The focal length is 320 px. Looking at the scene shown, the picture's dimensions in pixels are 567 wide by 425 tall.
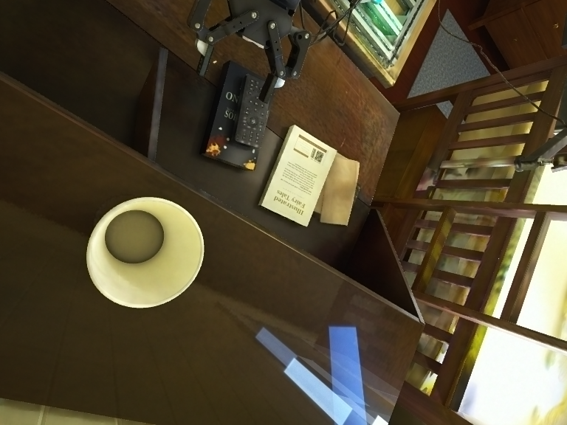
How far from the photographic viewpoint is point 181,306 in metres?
0.384

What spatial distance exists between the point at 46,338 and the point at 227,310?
18.9 centimetres

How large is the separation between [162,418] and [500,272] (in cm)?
107.1

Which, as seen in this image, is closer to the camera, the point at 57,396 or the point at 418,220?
the point at 57,396

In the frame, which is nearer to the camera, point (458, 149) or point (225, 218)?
point (225, 218)

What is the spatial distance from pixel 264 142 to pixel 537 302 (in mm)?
1472

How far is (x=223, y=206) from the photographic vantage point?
403 mm

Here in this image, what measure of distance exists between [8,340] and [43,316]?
3.3 centimetres

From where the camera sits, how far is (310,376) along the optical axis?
0.491 metres

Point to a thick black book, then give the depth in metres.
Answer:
[225, 113], 0.625 metres

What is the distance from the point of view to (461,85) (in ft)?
5.246

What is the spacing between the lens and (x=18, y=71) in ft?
1.601

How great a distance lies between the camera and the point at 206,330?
0.402 metres

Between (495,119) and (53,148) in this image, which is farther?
(495,119)

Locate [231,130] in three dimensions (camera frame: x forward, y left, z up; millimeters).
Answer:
(633, 104, 164)

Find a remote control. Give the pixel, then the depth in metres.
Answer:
(243, 128), 0.620 metres

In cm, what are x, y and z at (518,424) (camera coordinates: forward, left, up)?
(144.7, -107.1, -96.7)

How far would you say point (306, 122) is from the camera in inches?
30.31

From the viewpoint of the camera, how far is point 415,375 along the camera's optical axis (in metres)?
1.098
